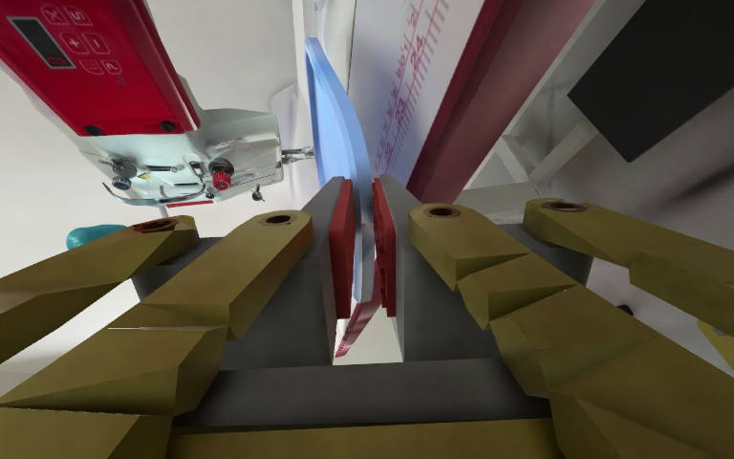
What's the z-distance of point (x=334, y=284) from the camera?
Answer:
58mm.
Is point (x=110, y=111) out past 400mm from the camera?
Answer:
No.
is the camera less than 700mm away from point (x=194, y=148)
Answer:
Yes.
